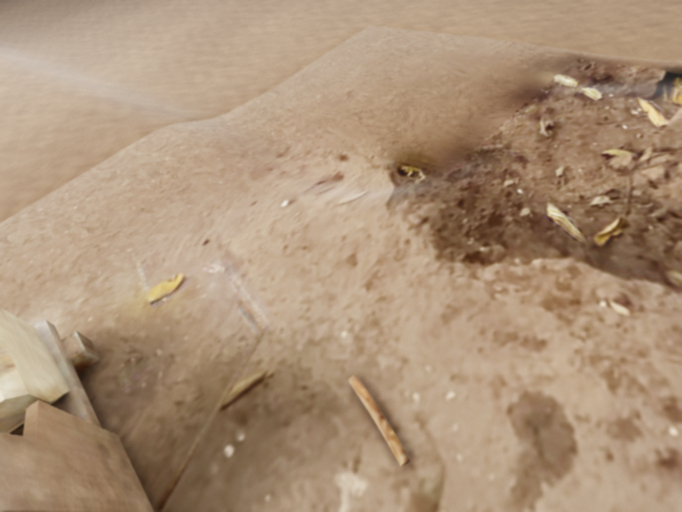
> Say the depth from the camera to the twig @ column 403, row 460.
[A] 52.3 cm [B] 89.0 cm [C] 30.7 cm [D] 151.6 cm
C
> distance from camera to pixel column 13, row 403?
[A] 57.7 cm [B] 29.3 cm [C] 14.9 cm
B
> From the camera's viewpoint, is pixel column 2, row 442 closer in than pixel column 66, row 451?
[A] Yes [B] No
A
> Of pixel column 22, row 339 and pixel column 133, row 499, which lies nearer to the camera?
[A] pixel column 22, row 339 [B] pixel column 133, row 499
B
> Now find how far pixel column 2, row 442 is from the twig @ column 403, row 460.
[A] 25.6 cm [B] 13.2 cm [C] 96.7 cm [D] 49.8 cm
A
